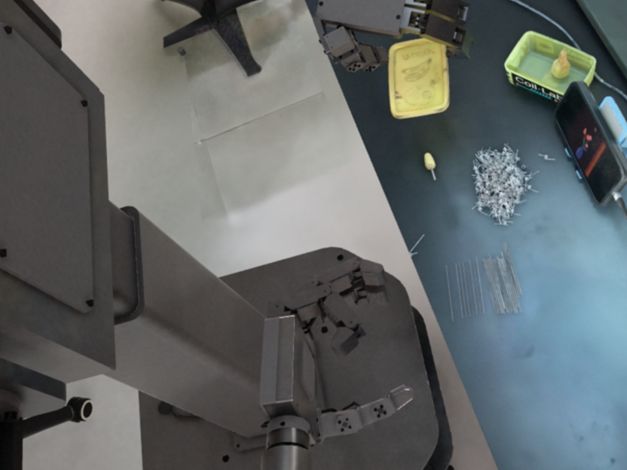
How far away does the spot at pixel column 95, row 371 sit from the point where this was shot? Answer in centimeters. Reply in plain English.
Looks like 72.1 cm.
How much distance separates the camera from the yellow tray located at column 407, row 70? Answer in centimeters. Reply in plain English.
Depth: 102.3 cm.
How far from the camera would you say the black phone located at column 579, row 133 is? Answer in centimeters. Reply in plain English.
Roughly 97.4 cm from the viewpoint.
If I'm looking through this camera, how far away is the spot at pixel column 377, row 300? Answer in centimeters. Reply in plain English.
Depth: 90.7 cm.
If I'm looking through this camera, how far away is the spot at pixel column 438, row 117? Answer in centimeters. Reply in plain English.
109.0 cm from the camera.
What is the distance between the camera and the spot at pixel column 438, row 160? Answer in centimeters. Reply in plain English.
106.4 cm, roughly.
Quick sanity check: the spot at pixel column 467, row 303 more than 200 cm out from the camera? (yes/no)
no
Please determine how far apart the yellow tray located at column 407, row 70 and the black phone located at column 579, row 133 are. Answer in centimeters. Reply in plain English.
Around 23.3 cm, point to point.
